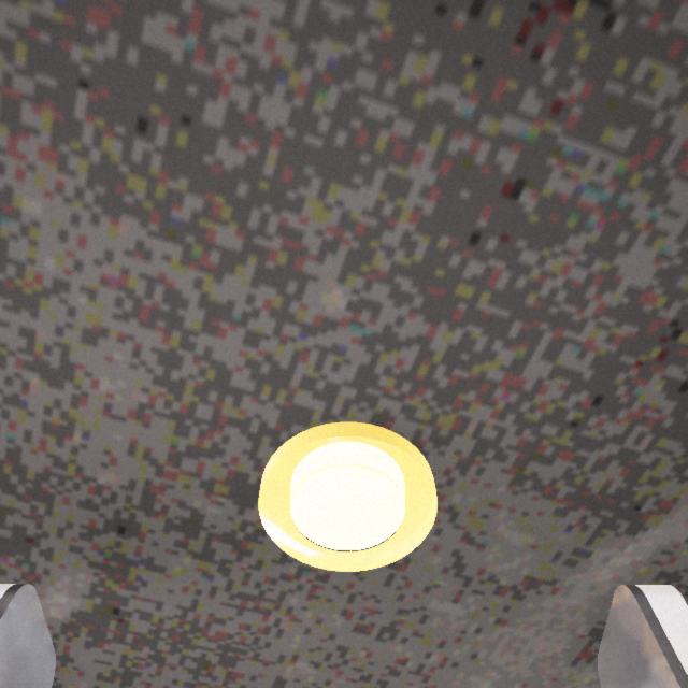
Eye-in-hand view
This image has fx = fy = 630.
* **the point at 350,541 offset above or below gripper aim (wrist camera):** Up 0.6 cm
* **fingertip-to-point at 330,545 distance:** 0.7 cm
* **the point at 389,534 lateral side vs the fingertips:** Right
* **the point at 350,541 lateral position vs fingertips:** Right 0.4 cm
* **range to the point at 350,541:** 10.3 cm
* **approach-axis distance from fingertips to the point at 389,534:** 0.5 cm
